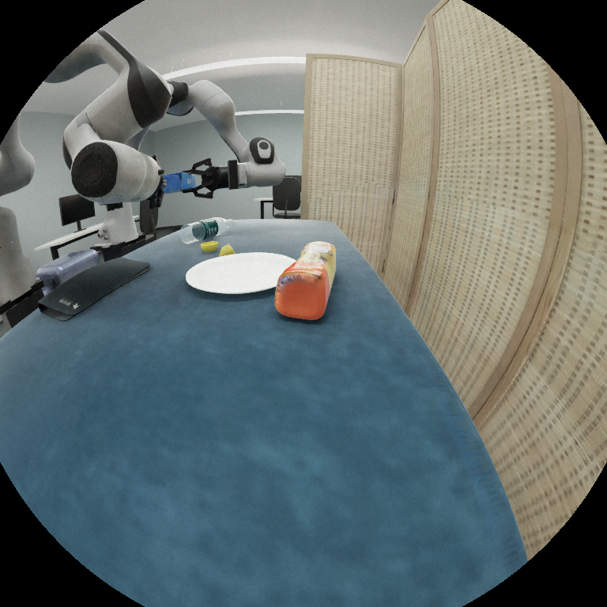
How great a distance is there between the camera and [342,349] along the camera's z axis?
0.235m

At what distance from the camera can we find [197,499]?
0.095 meters

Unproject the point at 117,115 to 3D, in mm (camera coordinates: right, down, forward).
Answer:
(-242, -244, 166)

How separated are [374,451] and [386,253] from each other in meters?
1.220

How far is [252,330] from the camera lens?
10.23 inches

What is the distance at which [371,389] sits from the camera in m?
0.186

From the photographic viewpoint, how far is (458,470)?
0.355ft

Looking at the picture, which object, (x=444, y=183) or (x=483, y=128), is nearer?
(x=483, y=128)

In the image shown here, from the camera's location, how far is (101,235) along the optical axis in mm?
659

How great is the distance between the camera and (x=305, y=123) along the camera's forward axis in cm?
93.4

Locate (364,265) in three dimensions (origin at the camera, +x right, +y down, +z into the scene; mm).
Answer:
(132, -82, 491)

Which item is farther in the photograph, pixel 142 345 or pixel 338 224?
pixel 338 224

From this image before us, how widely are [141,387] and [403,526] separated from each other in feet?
0.737

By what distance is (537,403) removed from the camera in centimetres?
24.2

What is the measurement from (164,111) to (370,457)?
0.457m

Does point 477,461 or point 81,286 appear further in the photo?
point 81,286

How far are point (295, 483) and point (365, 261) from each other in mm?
477
